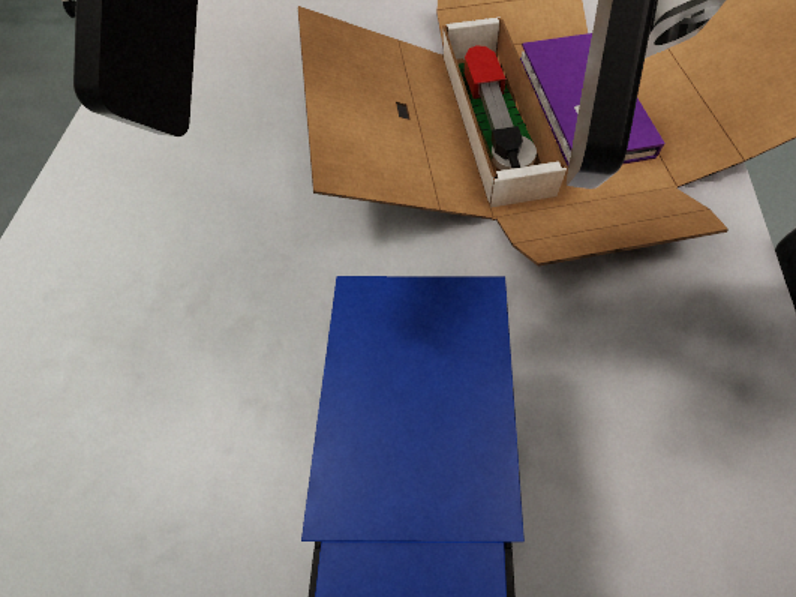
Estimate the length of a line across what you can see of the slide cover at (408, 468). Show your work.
Actual span ≈ 7.1 cm
Endpoints: (310, 468), (518, 468)
Apparent span = 518 - 310 = 208 px
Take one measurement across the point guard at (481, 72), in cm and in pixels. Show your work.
Actual span ≈ 3.2 cm
Endpoints: (466, 78), (500, 65)
Apparent span = √((500 - 466)² + (78 - 65)²) = 36 px
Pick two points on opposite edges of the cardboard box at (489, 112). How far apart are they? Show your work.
Actual span ≈ 6.4 cm
Endpoints: (463, 121), (536, 98)
Apparent span = √((536 - 463)² + (121 - 98)²) = 77 px
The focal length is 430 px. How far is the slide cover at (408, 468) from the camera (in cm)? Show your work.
Distance from the camera = focal length × actual span / apparent span = 430 × 7.1 / 208 = 14.7 cm
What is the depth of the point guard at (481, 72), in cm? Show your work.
Distance from the camera = focal length × actual span / apparent span = 430 × 3.2 / 36 = 38.2 cm
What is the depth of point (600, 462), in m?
0.26
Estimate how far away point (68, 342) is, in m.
0.30
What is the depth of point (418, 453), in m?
0.15
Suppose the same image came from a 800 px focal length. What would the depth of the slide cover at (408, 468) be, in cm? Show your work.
Distance from the camera = focal length × actual span / apparent span = 800 × 7.1 / 208 = 27.3 cm
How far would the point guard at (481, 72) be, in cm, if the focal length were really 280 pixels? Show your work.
Distance from the camera = focal length × actual span / apparent span = 280 × 3.2 / 36 = 24.9 cm
